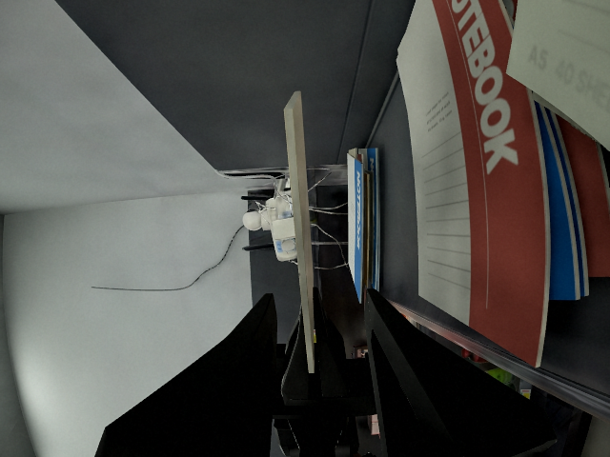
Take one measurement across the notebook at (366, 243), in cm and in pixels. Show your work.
Physical size ≈ 19.8 cm
Opposite edges: (366, 173), (366, 287)
Apparent size = 287 - 173 = 114 px
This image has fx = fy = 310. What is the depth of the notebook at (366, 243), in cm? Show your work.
Depth = focal length · physical size / apparent size = 310 · 19.8 / 114 = 53.8 cm
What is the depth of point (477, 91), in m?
0.145
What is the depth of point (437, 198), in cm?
22.4
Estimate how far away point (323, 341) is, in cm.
20.4
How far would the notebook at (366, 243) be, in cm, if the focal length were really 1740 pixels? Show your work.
Depth = focal length · physical size / apparent size = 1740 · 19.8 / 114 = 302.2 cm
